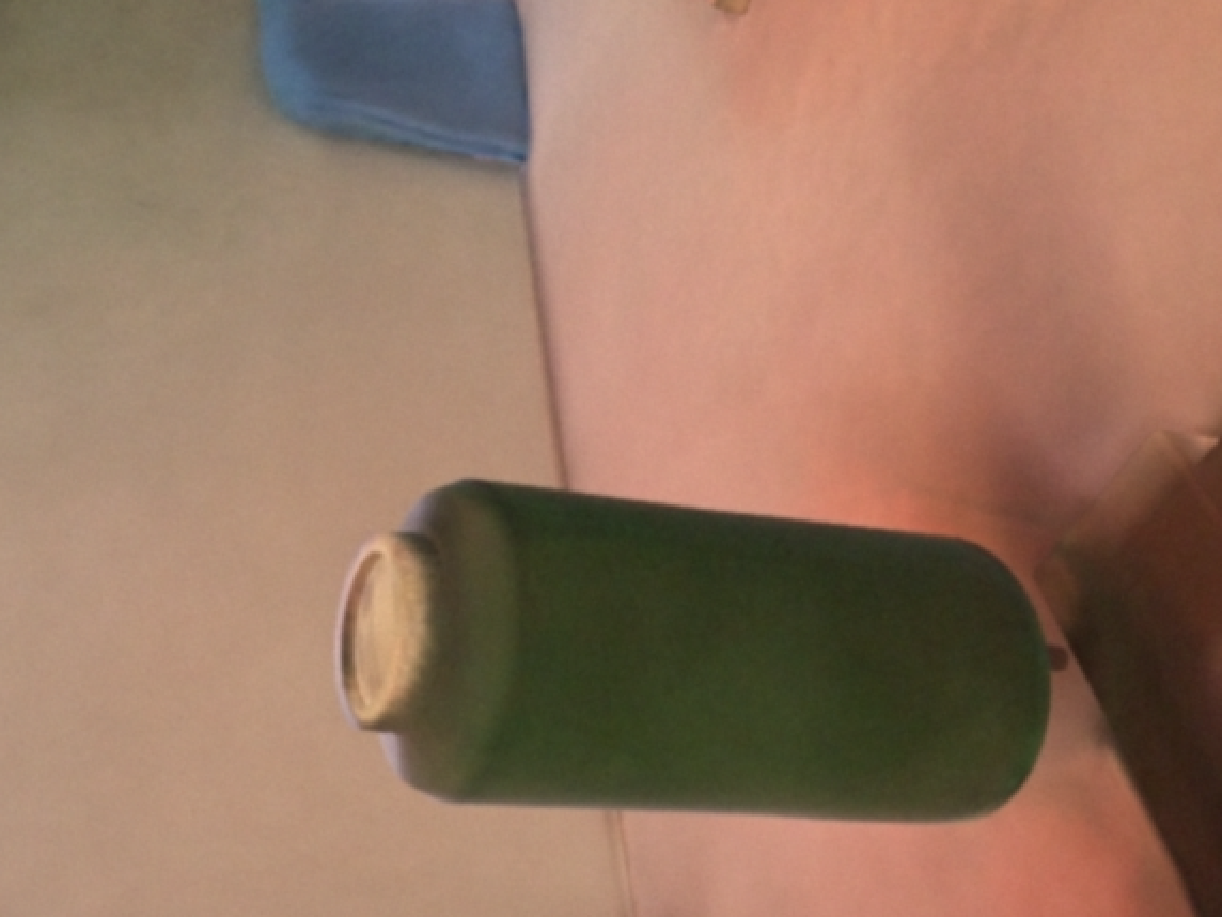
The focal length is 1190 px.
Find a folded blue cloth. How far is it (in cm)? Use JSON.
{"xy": [430, 82], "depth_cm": 79.0}
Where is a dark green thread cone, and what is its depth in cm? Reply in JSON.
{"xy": [545, 667], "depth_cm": 14.2}
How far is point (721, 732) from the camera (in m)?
0.155
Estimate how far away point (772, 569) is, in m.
0.165
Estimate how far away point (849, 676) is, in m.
0.164
